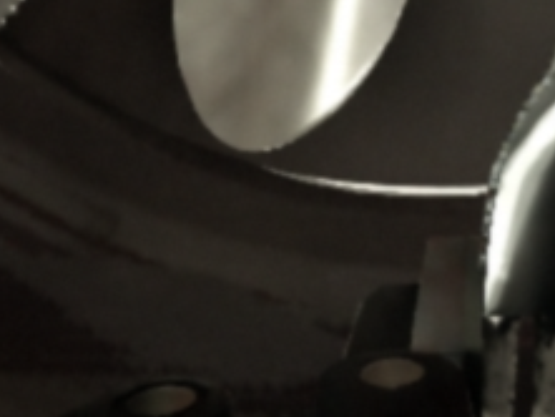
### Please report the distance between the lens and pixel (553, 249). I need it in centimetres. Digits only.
12.6

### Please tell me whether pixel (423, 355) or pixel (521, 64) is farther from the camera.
pixel (521, 64)

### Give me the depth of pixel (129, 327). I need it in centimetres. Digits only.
23.2

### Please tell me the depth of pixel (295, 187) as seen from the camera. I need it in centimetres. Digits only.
24.4

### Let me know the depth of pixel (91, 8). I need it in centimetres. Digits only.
23.4

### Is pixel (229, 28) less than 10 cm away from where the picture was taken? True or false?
False.

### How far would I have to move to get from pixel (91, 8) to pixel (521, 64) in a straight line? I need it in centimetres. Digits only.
8.2

